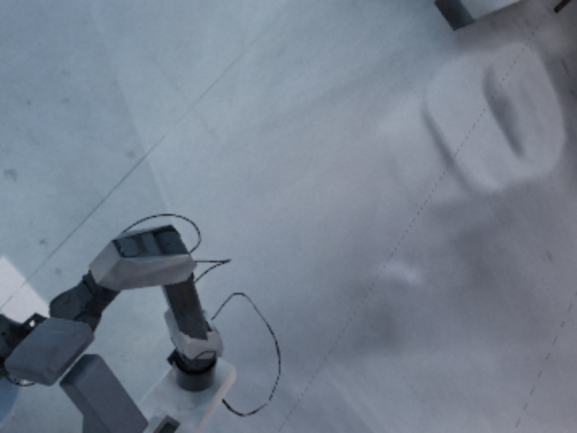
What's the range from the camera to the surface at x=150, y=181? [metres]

2.37 m.

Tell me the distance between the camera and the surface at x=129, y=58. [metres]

2.40 m.

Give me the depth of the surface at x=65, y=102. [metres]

2.24 m.

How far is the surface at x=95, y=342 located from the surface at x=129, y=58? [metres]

0.75 m.

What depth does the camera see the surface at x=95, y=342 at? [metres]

2.18 m.

